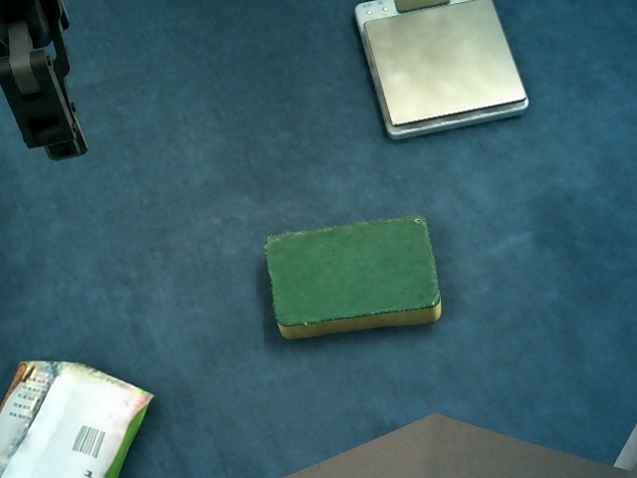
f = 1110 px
Relative to the camera, the kitchen scale at 413,63 sits at a depth of 81.2 centimetres.
Relative to the camera, the point at 120,4 sits at a depth of 88.0 centimetres.
Relative to the camera, the point at 114,317 sits at a depth of 74.8 centimetres.
Relative to the camera, the point at 70,304 sits at a depth of 75.4 centimetres.
Relative to the camera, the point at 570,316 sits at a depth of 72.7 centimetres.
Relative to the camera, the point at 69,317 sits at a depth of 75.0 centimetres.
